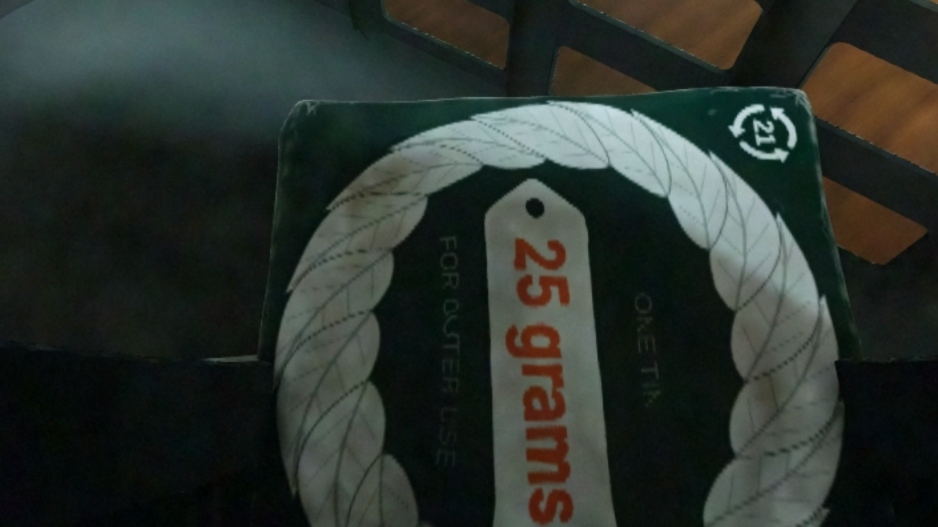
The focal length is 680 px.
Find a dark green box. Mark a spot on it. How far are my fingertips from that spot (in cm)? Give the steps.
Where the fingertips would meet: at (529, 406), depth ≈ 8.6 cm
Dark green box: at (635, 402), depth ≈ 6.7 cm
Ahead = object depth − fingertip depth = 6.7 − 8.6 = -1.9 cm
Right of the fingertips ≈ 0.9 cm
Down from the fingertips ≈ -0.5 cm
Total distance = √(ahead² + right² + down²) = √((-1.9)² + 0.9² + (-0.5)²) = 2.2 cm
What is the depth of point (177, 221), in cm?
14.1
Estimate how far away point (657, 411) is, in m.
0.07
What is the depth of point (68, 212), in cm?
14.3
